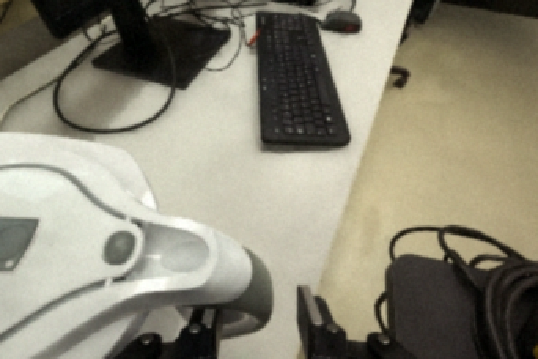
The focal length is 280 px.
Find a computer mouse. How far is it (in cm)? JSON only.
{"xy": [332, 24], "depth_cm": 72.4}
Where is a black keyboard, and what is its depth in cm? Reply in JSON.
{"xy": [290, 79], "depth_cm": 56.9}
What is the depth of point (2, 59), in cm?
63.8
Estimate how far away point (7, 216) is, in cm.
12.3
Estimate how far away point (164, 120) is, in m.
0.539
